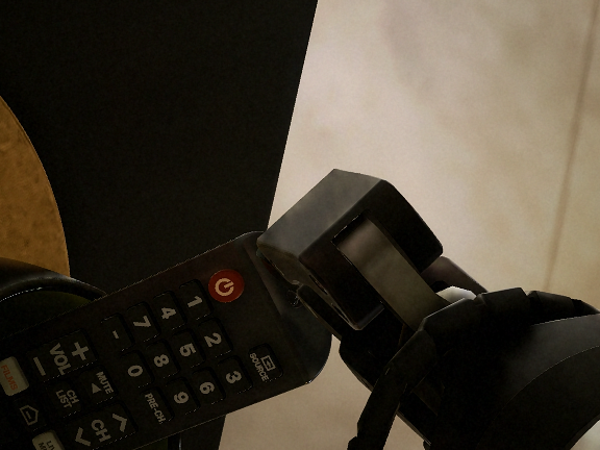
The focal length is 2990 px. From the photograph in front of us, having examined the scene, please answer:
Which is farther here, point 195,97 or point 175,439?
point 195,97

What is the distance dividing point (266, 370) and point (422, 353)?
17.3cm

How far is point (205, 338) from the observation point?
0.805m

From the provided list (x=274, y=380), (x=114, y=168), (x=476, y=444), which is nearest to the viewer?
(x=476, y=444)

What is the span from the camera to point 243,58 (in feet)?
3.350

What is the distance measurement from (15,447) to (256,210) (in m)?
0.208

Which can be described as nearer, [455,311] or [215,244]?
[455,311]

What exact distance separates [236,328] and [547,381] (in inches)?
7.64

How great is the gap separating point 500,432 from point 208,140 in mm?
403

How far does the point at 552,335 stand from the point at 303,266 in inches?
2.25

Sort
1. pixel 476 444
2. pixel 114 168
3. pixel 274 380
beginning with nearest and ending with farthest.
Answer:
pixel 476 444 < pixel 274 380 < pixel 114 168

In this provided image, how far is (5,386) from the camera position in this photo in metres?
0.831

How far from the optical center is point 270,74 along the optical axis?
3.375ft

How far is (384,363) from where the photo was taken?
701mm

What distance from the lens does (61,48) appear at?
97.2cm

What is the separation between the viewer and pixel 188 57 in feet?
3.299

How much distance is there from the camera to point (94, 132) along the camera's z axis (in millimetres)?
979

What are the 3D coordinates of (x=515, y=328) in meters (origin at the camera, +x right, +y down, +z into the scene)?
(0.047, 0.023, 0.649)

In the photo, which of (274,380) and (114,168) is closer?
(274,380)

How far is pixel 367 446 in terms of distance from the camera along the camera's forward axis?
0.625 m

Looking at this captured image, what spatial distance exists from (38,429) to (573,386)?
0.254 m

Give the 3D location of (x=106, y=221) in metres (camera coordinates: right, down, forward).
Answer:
(-0.063, -0.001, 0.981)

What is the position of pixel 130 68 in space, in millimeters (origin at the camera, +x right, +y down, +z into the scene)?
(-56, -52, 990)
